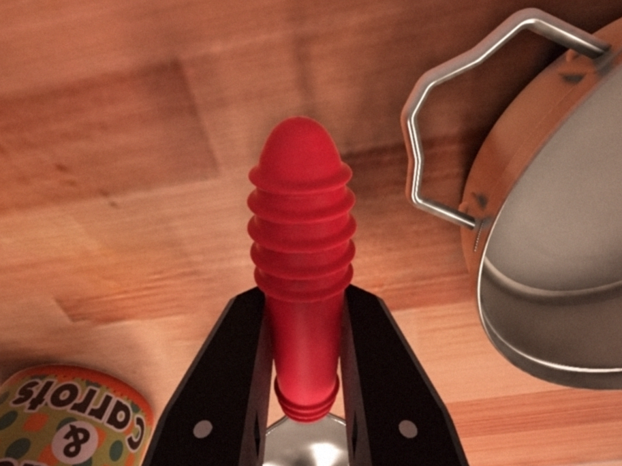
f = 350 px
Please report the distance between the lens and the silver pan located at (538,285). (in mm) The silver pan located at (538,285) sits about 126 millimetres away.
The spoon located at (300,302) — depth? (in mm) I'd estimate 68 millimetres.
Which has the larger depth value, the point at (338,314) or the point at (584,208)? The more distant is the point at (584,208).
